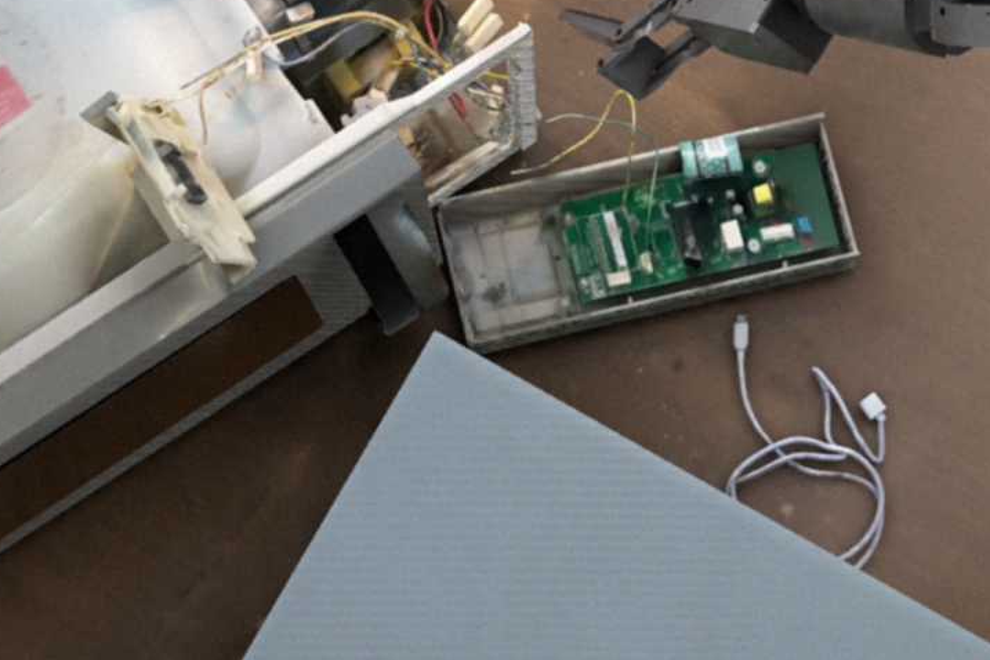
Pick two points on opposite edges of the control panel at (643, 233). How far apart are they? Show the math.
Actual size ≈ 27.2 cm
Edges: (451, 278), (840, 188)
Size in pixels = √((840 - 451)² + (278 - 188)²) = 399 px
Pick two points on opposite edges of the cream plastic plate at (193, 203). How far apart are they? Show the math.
Actual size ≈ 12.7 cm
Edges: (112, 91), (245, 275)
Size in pixels = √((245 - 112)² + (275 - 91)²) = 227 px
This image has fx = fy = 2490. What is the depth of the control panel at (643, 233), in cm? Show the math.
Distance = focal length × actual size / size in pixels = 2490 × 27.2 / 399 = 169.7 cm
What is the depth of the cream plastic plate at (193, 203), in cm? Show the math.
Distance = focal length × actual size / size in pixels = 2490 × 12.7 / 227 = 139.3 cm
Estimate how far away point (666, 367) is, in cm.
168.8
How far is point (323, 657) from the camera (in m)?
1.181
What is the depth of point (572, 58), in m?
1.734
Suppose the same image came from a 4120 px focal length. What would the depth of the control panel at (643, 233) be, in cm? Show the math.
Distance = focal length × actual size / size in pixels = 4120 × 27.2 / 399 = 280.9 cm
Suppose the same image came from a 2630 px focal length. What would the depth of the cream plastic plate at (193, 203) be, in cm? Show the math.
Distance = focal length × actual size / size in pixels = 2630 × 12.7 / 227 = 147.1 cm
